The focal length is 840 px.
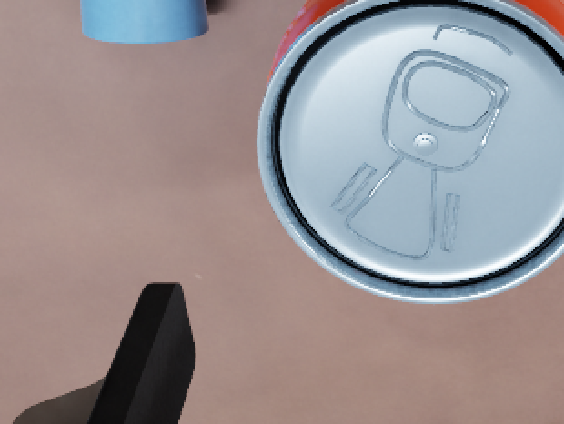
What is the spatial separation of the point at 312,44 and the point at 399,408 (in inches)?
17.77

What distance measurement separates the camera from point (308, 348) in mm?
736

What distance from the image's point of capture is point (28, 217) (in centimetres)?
72.0

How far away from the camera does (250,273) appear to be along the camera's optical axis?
2.322ft

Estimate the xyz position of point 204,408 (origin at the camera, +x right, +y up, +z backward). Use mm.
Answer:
(-67, -180, -794)

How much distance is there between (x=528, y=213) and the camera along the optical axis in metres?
0.405

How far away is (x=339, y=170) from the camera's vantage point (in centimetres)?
41.4

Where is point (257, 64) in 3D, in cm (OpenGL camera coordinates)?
(-1.5, 10.5, -61.4)

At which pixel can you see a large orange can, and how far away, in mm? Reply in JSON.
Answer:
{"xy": [428, 97], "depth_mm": 384}

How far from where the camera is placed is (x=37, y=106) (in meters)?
0.667

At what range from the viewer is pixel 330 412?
769mm

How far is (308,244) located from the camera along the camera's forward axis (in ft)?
1.417
